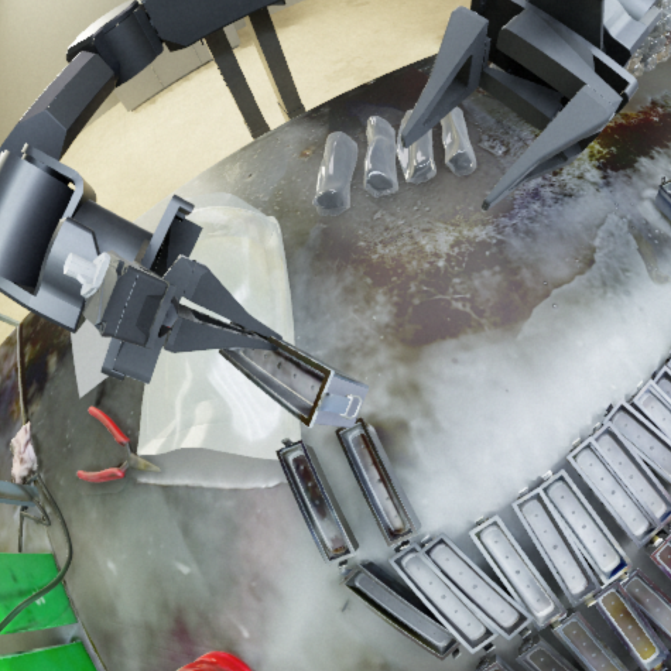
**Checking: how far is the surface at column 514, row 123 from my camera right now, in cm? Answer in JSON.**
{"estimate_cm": 49.7}

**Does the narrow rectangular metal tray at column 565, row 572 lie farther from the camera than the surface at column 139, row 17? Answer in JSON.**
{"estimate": false}

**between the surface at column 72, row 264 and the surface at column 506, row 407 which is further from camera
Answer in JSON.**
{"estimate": "surface at column 506, row 407"}

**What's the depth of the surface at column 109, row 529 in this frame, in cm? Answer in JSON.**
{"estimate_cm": 45.2}

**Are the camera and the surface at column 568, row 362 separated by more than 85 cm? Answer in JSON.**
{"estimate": false}

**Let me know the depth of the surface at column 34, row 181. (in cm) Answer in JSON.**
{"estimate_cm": 14.7}

